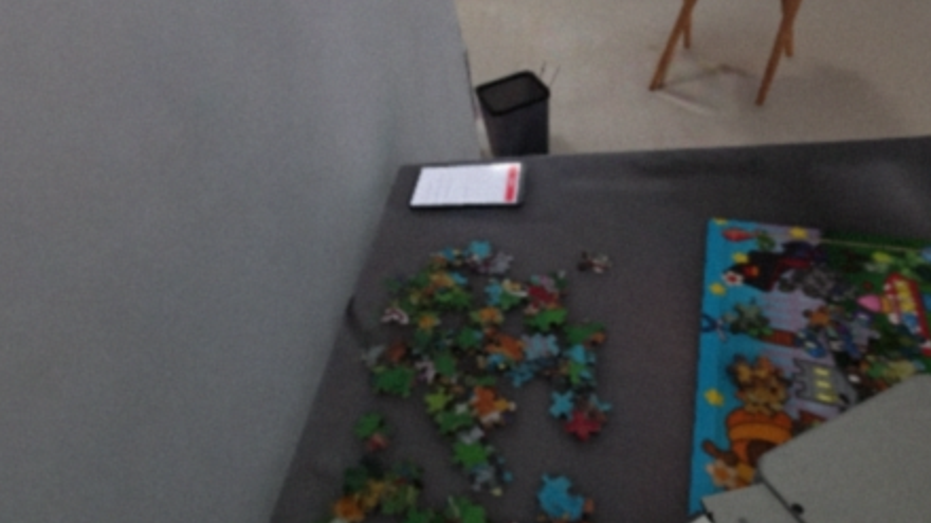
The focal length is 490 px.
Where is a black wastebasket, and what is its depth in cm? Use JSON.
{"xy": [506, 115], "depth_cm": 160.4}
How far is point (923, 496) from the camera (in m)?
0.26
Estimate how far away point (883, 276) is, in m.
0.42
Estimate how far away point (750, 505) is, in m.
0.28
